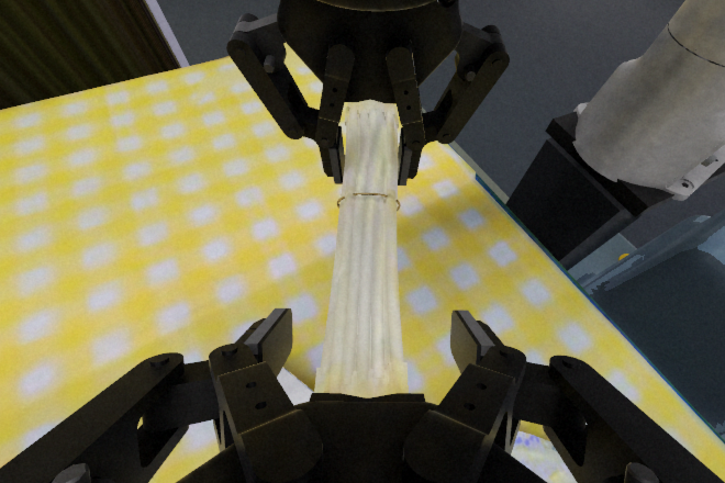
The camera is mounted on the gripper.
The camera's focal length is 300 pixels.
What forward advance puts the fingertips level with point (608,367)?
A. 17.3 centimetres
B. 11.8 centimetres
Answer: B
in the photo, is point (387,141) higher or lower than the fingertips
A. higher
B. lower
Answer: A
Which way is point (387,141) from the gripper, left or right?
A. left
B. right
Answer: B
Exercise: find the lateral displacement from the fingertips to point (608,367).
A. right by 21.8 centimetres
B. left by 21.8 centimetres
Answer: A
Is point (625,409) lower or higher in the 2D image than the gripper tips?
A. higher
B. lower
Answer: B
